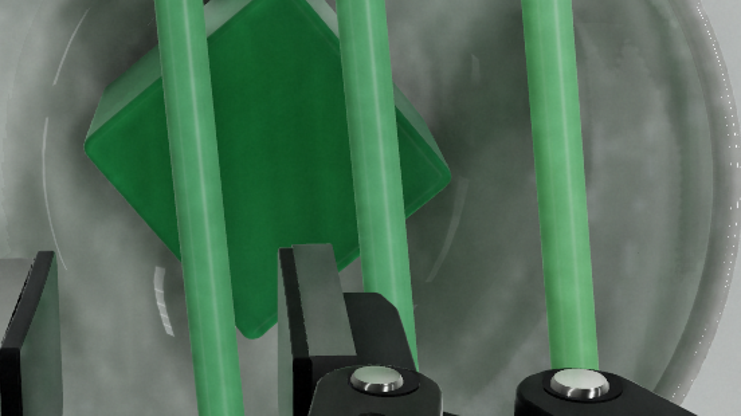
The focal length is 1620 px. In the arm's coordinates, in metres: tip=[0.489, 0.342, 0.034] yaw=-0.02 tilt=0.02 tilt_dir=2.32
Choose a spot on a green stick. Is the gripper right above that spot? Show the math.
Green stick: pixel (184, 94)
Spot straight below the gripper: (186, 181)
Gap right in the picture ≈ 0.000 m
Gap up in the picture ≈ 0.015 m
Picture right, in the arm's axes = (cos(yaw), sin(yaw)) = (cos(-0.02), sin(-0.02)) = (1.000, -0.020)
Picture up, in the arm's axes = (-sin(yaw), cos(yaw)) = (0.020, 1.000)
Move = gap right · picture right + gap up · picture up = 0.000 · (1.000, -0.020) + 0.015 · (0.020, 1.000) = (0.000, 0.015) m
Goal = tip + move = (0.489, 0.342) + (0.000, 0.015) = (0.489, 0.357) m
Length of the move = √(0.000² + 0.015²) = 0.015 m
Lined up (within 0.02 m)? 0.015 < 0.02, so yes
